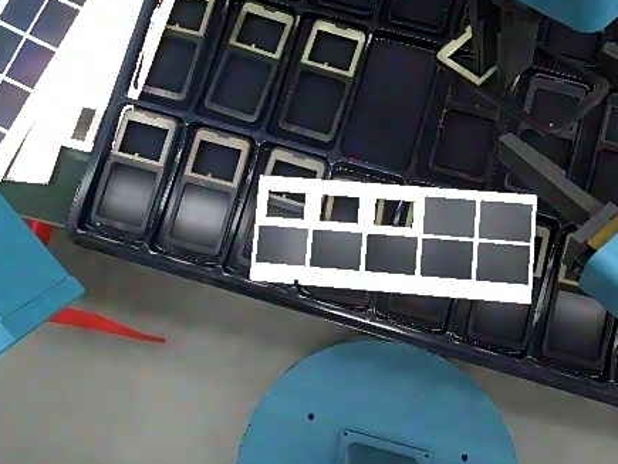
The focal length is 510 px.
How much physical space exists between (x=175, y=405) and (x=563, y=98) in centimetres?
117.4

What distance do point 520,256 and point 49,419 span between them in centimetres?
132.7

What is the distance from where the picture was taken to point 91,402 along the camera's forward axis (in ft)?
4.33

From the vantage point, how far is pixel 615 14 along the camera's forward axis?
0.22 meters

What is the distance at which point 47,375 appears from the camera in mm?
1340

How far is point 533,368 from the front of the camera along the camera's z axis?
38.8 centimetres

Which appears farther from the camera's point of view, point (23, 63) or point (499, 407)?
point (499, 407)

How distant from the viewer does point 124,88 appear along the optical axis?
0.45 metres

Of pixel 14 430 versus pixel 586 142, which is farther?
pixel 14 430

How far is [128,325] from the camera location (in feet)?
4.42

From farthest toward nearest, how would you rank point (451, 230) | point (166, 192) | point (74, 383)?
point (74, 383), point (166, 192), point (451, 230)

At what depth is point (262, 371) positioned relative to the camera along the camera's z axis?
1302mm

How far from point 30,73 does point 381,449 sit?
33.23 inches

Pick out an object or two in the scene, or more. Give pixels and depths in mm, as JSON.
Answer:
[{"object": "dark tray", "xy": [380, 151], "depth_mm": 434}]

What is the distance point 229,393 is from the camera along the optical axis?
4.262ft

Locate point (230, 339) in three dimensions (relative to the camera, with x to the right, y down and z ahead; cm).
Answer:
(-20.1, 28.0, 132.1)

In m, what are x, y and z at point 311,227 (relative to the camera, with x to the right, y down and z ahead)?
(0.003, -0.003, 0.418)

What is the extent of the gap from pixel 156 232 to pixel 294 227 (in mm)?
117
